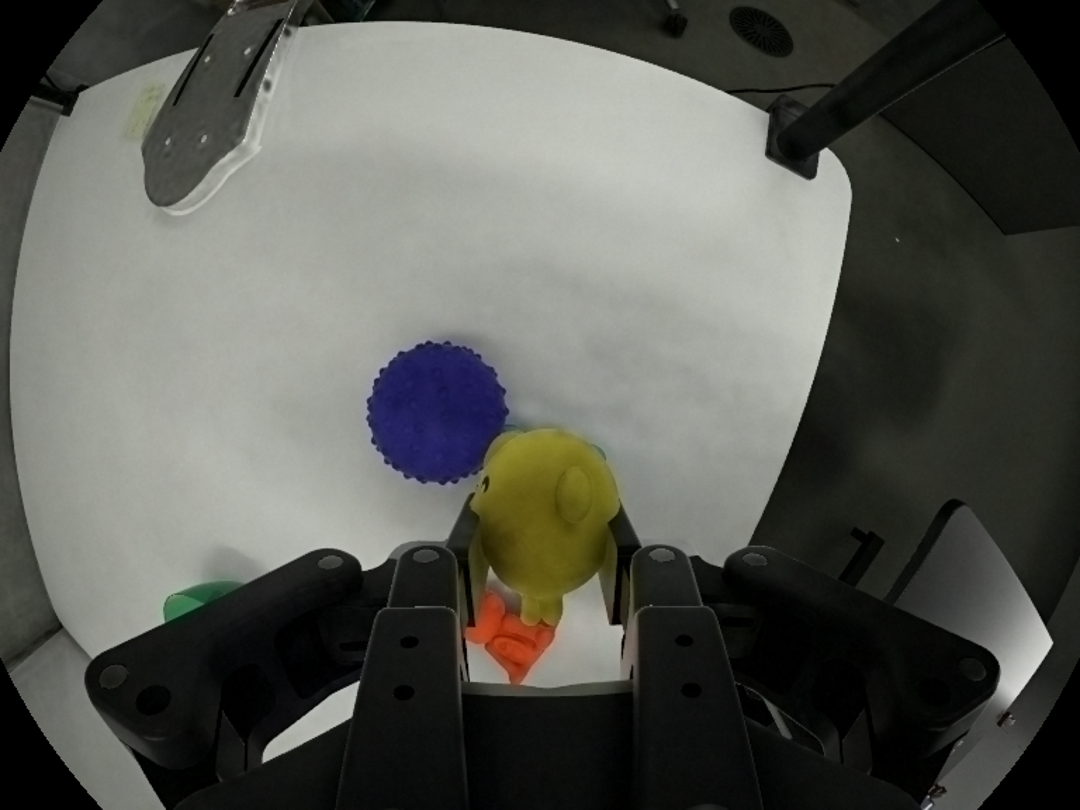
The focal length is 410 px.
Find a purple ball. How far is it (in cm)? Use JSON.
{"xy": [433, 415], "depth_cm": 20.0}
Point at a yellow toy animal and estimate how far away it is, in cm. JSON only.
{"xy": [536, 528], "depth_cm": 8.9}
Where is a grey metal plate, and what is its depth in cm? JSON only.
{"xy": [228, 61], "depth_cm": 21.4}
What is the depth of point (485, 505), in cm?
9.7
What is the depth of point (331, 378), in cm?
28.2
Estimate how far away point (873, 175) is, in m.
0.787
